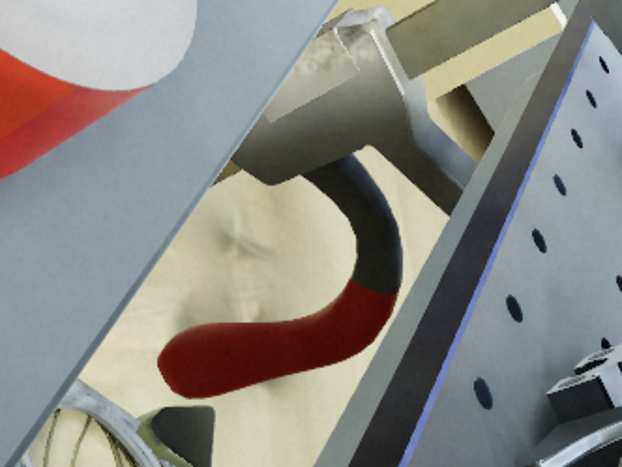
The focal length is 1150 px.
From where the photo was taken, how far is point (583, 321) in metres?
0.26

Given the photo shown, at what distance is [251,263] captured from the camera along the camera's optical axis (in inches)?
58.93

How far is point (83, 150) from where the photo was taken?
14.9cm

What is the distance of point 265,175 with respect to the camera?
1.264 ft

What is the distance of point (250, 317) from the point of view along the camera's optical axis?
4.746 feet

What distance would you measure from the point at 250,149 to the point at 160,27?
0.832ft

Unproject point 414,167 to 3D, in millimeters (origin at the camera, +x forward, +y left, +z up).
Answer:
(367, -33, 21)

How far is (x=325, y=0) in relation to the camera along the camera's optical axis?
227 mm

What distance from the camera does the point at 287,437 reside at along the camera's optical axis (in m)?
1.41

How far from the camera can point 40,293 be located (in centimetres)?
13.3

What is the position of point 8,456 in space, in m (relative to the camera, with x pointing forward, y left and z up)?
(0.120, 0.032, -0.023)

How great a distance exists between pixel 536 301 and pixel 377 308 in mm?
159

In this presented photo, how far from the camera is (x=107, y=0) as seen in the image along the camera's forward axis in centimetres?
12.3

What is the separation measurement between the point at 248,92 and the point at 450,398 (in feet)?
0.20

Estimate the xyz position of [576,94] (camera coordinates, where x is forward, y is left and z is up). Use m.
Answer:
(0.322, -0.073, 0.039)
